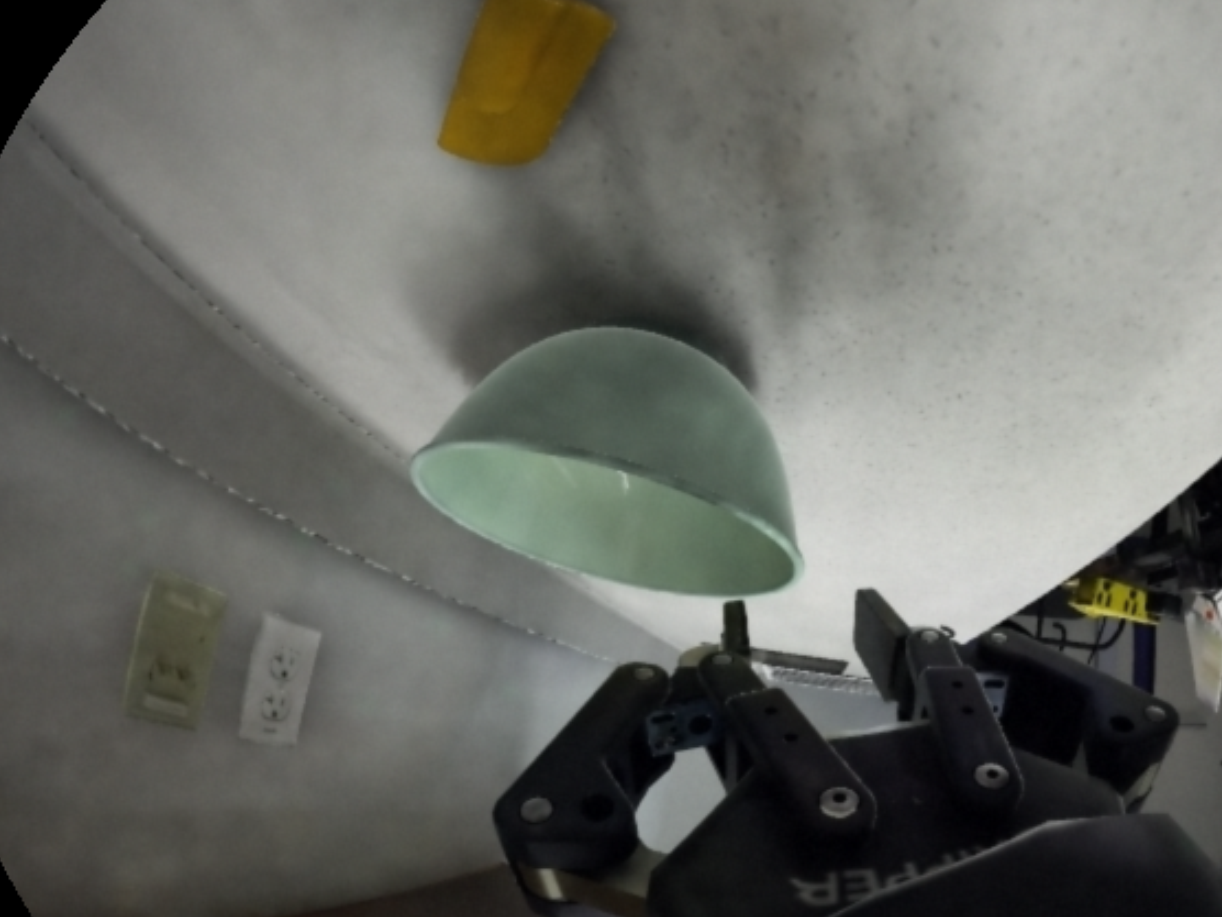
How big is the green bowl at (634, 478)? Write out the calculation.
Real size: about 11.6 cm
Opposite edges: (463, 402), (790, 496)
Size in the image = sqrt((790 - 463)^2 + (496 - 402)^2) = 340 px
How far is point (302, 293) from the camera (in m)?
0.23
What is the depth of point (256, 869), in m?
0.29
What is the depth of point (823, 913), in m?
0.05
